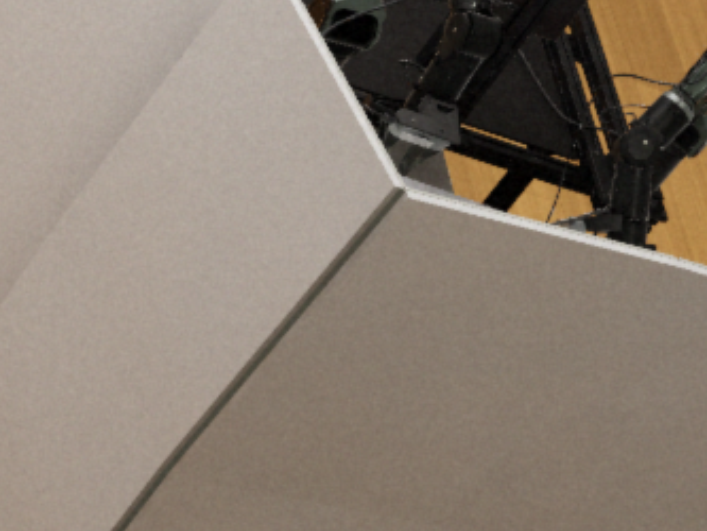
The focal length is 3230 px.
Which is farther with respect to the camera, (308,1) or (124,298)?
(308,1)

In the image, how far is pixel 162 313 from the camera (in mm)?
4118

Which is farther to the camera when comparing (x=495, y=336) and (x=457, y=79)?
(x=457, y=79)

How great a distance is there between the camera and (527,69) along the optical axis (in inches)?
202.44

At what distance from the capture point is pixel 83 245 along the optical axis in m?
4.25

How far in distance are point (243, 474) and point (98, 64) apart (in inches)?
22.54

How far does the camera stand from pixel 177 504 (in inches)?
163.77

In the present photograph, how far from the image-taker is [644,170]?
4574 millimetres

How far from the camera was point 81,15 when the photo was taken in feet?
13.99

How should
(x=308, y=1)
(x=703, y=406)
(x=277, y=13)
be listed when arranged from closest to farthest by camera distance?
(x=277, y=13)
(x=703, y=406)
(x=308, y=1)

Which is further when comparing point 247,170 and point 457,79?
point 457,79

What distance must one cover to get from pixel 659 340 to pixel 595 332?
0.300 ft

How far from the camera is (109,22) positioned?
4217 mm

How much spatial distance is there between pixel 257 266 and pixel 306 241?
10.0 centimetres

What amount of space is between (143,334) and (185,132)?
27.1 centimetres

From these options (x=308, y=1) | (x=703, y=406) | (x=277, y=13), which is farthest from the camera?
(x=308, y=1)

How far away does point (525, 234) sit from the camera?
3863mm

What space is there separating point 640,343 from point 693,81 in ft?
2.14

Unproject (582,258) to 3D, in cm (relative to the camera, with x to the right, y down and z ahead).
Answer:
(27.9, -0.9, 392.1)

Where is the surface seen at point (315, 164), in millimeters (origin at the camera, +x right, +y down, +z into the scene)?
(-46, -121, 3882)

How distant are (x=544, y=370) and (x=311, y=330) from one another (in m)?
0.34

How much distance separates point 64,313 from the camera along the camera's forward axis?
4285mm

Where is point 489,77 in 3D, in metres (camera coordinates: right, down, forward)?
(0.203, -0.281, 4.824)
